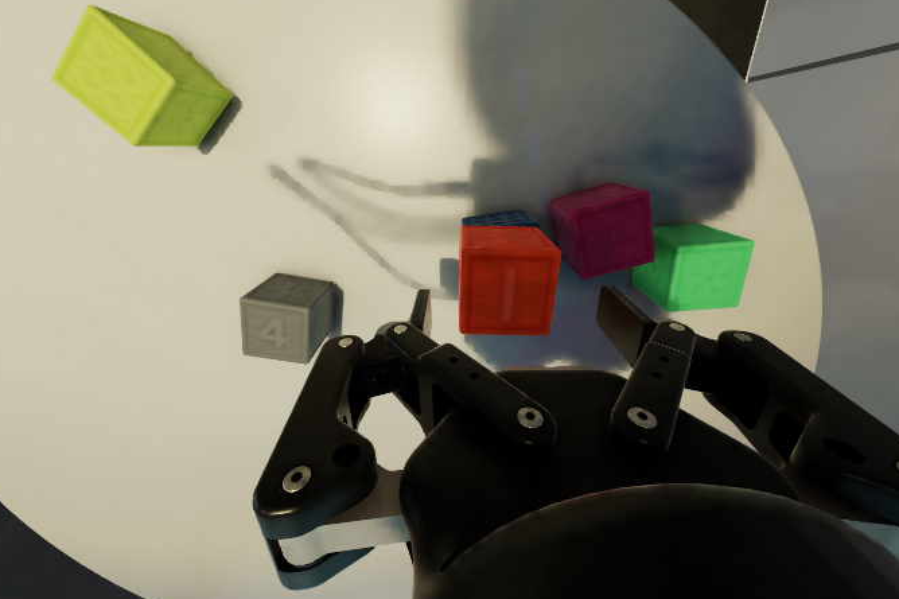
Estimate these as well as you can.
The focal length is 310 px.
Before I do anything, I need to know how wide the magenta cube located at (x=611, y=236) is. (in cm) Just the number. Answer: 7.0
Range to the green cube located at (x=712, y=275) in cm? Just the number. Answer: 22.8
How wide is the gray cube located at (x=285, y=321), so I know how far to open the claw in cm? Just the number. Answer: 7.8
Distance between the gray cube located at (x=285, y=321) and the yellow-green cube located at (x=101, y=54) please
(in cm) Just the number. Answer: 19.3
